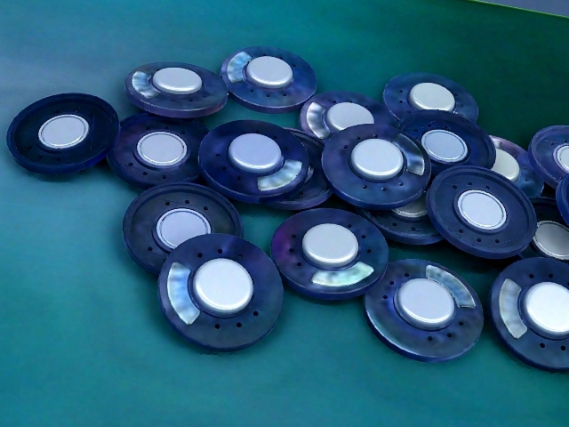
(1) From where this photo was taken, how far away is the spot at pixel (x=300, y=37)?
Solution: 35.8 centimetres
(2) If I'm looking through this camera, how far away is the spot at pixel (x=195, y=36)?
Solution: 34.9 centimetres
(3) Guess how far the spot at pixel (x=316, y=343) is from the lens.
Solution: 25.5 centimetres
